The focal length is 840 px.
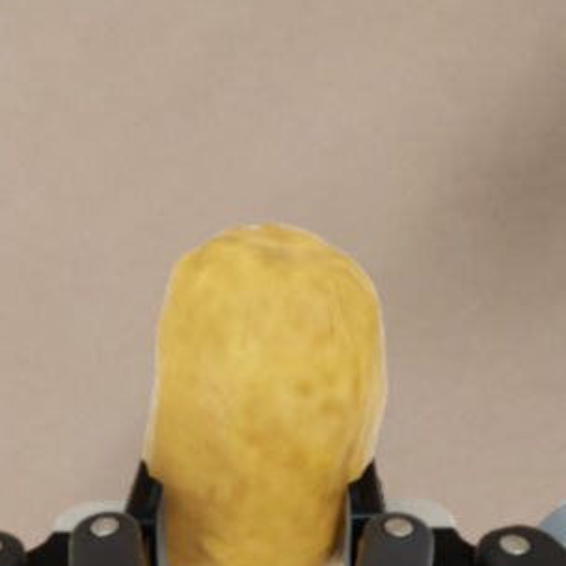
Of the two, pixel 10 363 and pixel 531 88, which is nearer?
pixel 531 88

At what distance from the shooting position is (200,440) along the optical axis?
0.151 meters

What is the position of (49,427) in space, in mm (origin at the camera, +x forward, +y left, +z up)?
(345, 95, -59)

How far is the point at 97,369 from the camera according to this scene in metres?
0.335

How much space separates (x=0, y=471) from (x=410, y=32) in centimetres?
24.0

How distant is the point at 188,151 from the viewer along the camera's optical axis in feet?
0.990

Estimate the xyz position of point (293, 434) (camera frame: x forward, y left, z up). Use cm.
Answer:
(14.8, -0.2, -2.6)

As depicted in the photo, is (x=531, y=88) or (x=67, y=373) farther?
(x=67, y=373)

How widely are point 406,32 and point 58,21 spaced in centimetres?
11.9

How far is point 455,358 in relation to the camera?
0.329 m

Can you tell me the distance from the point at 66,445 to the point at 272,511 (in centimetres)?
21.4

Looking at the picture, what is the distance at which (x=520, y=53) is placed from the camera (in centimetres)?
28.6

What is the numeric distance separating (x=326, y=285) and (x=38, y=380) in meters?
0.221

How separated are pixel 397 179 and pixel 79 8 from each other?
0.413 feet

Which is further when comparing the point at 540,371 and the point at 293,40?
the point at 540,371

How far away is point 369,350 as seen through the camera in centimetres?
15.2

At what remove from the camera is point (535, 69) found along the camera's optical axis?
288 mm

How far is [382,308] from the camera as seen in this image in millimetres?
322

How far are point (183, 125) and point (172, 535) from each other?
171 millimetres

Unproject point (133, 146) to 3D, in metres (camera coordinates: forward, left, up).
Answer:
(0.301, 0.054, 0.049)

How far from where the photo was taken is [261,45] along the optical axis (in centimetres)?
28.8
